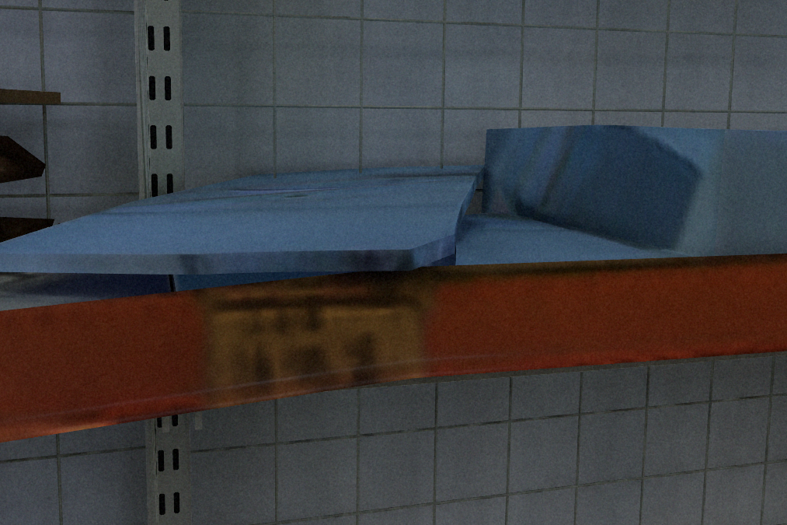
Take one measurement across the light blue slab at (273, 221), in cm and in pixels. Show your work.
Actual span ≈ 20.6 cm
Endpoints: (47, 227), (462, 217)
Apparent span = √((462 - 47)² + (227 - 217)²) = 415 px
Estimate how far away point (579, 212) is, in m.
0.491
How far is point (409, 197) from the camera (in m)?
0.435
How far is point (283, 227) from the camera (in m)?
0.355
